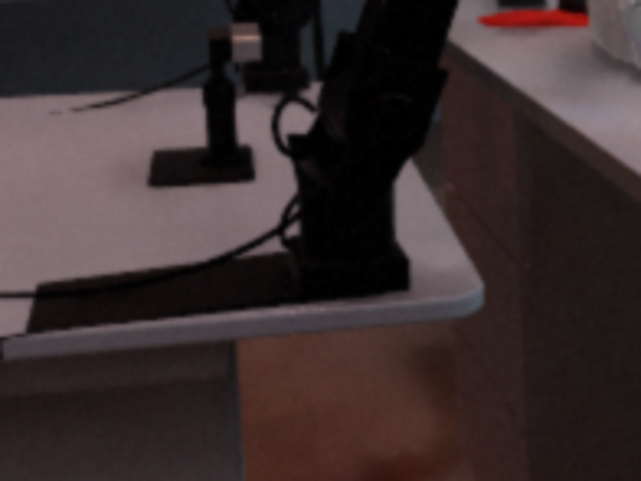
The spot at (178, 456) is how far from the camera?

0.960 meters

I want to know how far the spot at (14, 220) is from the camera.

0.987 meters

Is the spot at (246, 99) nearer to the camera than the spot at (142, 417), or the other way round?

the spot at (142, 417)

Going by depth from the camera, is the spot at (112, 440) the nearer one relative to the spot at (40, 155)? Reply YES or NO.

YES

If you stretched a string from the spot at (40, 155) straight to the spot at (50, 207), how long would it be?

0.168 meters

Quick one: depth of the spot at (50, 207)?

1.014 meters

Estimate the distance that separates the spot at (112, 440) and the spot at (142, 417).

0.026 meters

